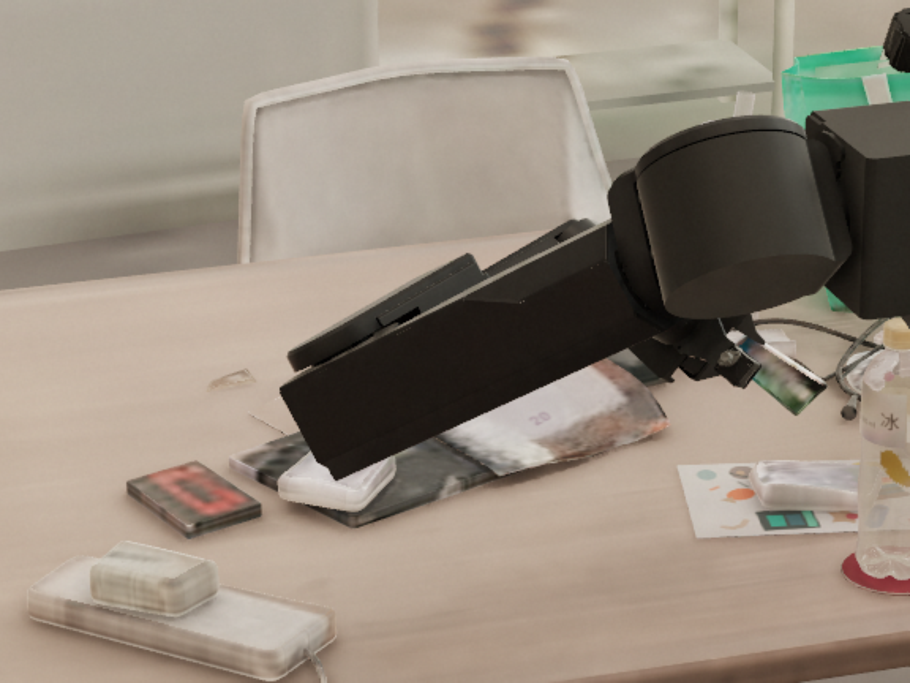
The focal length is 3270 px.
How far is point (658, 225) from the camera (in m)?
2.221
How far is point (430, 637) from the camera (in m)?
2.704
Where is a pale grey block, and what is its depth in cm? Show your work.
Pixel: (154, 569)
Endpoints: (90, 568), (217, 590)
Apparent size = √((217 - 90)² + (590 - 568)²) = 129 px
True size ≈ 10.7 cm
Depth = focal length × true size / apparent size = 3270 × 10.7 / 129 = 271.2 cm
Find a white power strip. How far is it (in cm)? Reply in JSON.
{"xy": [250, 630], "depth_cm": 266.7}
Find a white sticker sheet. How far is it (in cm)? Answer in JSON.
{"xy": [725, 484], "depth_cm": 295.5}
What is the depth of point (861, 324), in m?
3.296
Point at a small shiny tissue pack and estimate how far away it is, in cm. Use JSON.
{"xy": [823, 484], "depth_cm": 290.2}
